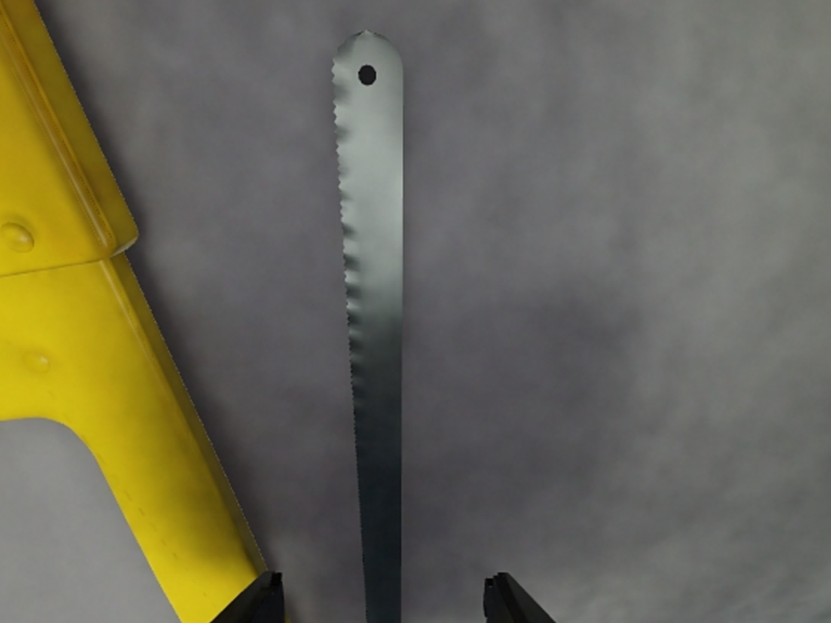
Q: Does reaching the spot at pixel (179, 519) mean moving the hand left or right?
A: Left.
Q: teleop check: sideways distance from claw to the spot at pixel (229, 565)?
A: 4.2 cm left.
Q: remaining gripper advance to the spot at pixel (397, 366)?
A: 0.6 cm.
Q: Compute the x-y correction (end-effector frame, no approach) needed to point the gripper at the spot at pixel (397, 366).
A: 0.3 cm right and 5.5 cm up.
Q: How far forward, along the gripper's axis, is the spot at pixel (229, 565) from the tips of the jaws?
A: 1.1 cm.
